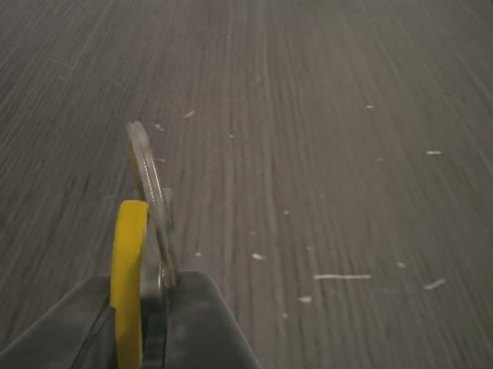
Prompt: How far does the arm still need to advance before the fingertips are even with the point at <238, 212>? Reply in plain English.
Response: In the gripper's forward direction, the gap from the tips to the point at <238, 212> measures 126 mm.

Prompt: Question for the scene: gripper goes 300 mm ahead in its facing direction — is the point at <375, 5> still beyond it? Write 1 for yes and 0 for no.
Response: 1

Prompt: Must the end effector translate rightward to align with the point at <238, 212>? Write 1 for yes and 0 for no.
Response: 1

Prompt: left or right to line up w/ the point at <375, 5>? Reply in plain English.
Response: The lateral correction needed for the point at <375, 5> is to the right.

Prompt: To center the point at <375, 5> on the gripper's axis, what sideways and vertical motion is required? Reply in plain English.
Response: The in-plane displacement from the gripper axis to the point at <375, 5> amounts to 118 mm right and 55 mm down.

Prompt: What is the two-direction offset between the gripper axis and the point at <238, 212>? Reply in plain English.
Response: To center the point at <238, 212> on the tool axis, the gripper moves 18 mm right and 61 mm down.

